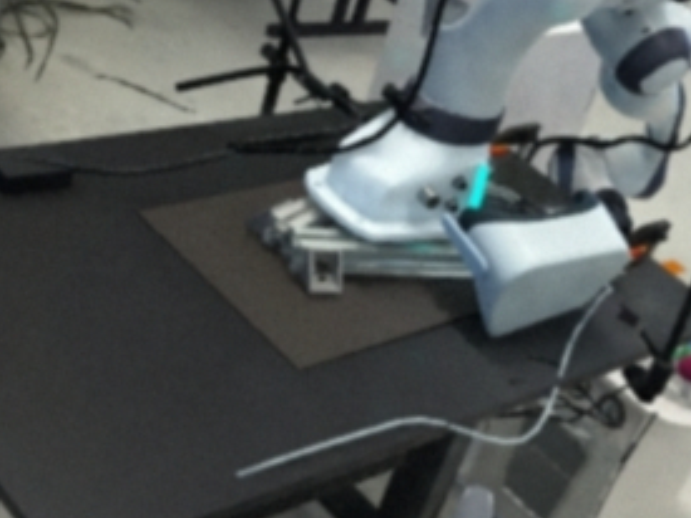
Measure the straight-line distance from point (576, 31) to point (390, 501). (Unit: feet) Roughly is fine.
3 ft
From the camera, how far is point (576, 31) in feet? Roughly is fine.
8 ft
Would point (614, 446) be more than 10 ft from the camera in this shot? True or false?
false
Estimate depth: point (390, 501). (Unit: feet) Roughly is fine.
7 ft
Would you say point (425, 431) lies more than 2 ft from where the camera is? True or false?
true
